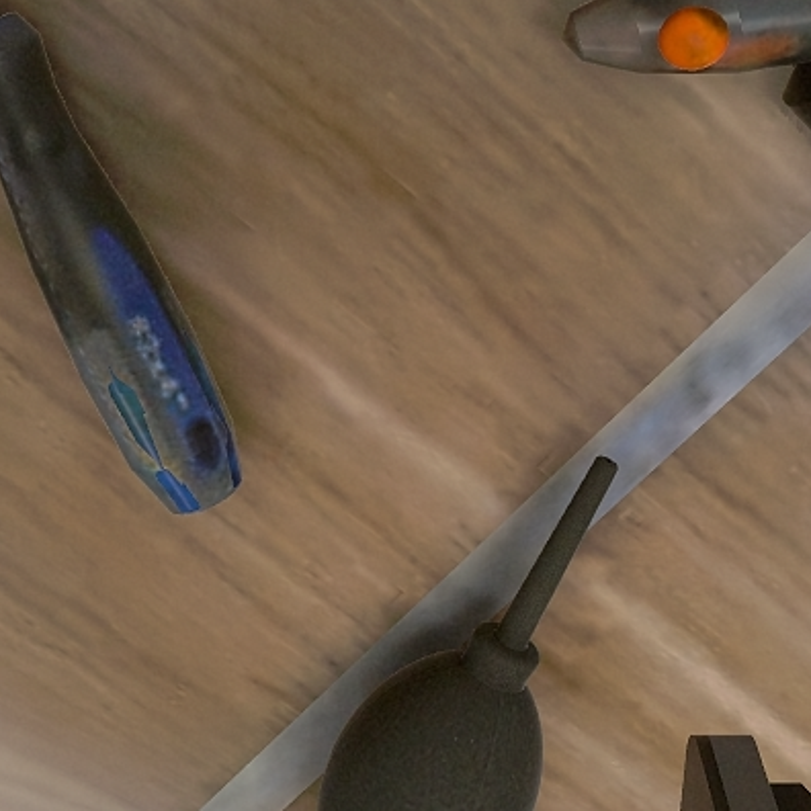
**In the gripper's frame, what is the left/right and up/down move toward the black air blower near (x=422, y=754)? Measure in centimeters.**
1.1 centimeters right and 10.5 centimeters down

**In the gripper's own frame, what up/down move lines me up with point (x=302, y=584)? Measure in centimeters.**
8.6 centimeters down

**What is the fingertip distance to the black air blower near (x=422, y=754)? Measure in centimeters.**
~16.3 centimeters

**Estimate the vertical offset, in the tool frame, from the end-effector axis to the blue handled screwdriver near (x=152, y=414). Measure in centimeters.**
2.3 centimeters down

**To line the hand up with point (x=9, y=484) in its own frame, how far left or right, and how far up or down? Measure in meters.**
0.095 meters left and 0.056 meters down

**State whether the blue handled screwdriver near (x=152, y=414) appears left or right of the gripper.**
Left

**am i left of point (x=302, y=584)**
Nope

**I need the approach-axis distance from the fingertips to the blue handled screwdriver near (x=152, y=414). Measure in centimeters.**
~14.2 centimeters

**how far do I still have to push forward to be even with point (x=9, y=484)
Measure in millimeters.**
~169 millimeters

